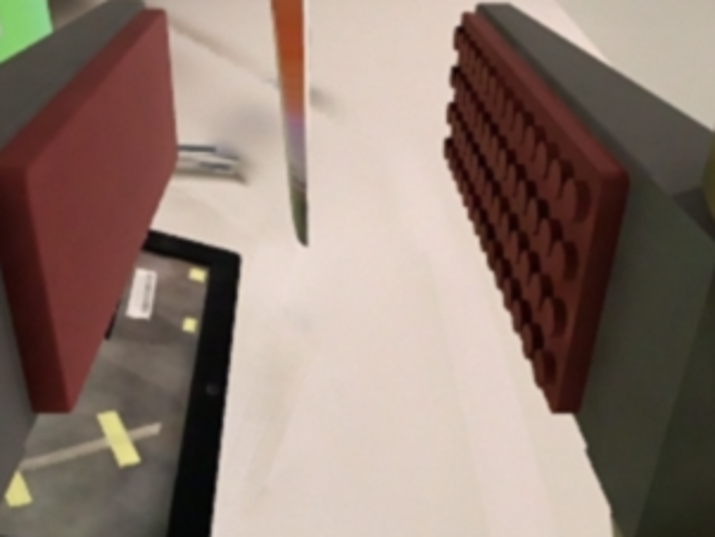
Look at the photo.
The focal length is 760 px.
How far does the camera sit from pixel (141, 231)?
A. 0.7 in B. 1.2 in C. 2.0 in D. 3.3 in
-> D. 3.3 in
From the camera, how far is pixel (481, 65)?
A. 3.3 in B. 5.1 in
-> A. 3.3 in
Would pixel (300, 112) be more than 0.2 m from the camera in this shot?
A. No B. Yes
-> A. No
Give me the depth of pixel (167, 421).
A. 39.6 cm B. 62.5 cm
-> A. 39.6 cm
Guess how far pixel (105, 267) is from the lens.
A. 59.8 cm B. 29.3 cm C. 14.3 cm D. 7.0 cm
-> D. 7.0 cm
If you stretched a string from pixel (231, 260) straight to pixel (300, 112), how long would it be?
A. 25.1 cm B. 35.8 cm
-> B. 35.8 cm
